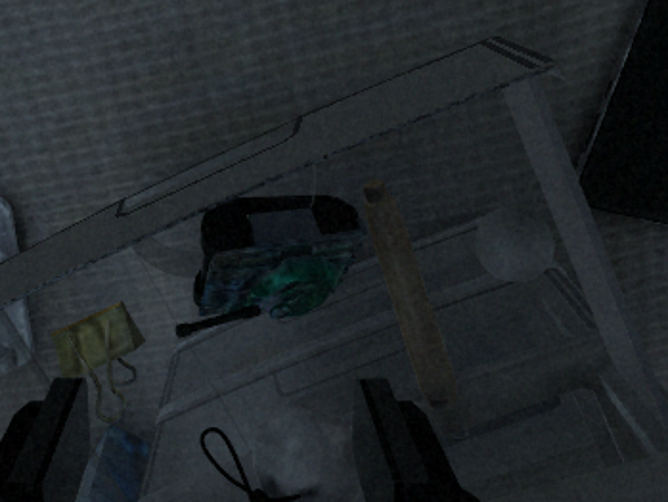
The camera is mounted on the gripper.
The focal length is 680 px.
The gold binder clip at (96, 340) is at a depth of 10.0 in.
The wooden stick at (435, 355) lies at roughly 10.2 in from the camera.
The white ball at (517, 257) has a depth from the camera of 9.1 in.
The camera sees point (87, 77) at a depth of 13.6 in.
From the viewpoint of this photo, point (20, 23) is 13.0 in away.
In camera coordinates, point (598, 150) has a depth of 14.8 in.
